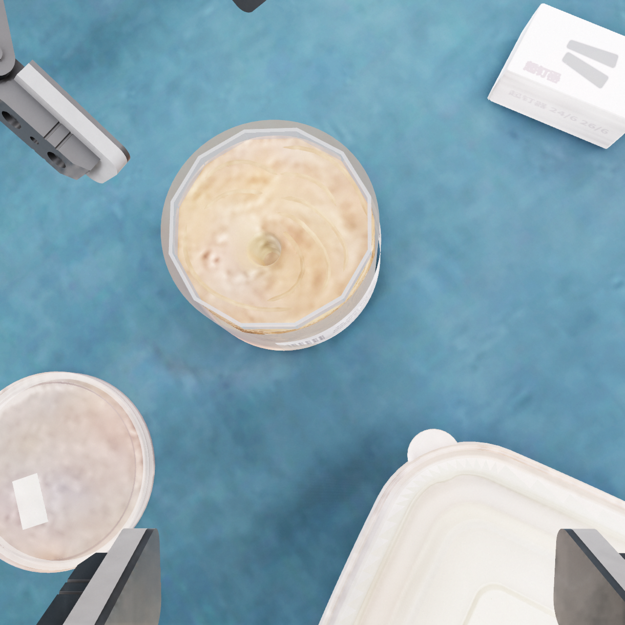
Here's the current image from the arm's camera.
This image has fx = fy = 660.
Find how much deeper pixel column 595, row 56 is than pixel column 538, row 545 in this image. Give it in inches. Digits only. 2.4
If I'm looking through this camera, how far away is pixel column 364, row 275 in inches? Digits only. 10.1
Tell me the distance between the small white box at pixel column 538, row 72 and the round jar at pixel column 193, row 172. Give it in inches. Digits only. 5.9
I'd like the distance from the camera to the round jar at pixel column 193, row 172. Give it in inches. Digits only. 10.0
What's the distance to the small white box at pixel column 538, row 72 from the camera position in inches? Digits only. 10.8
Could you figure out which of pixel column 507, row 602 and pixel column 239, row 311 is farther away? pixel column 239, row 311
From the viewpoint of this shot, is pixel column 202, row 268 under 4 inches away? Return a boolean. false
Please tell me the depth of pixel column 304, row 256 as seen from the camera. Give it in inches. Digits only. 9.9
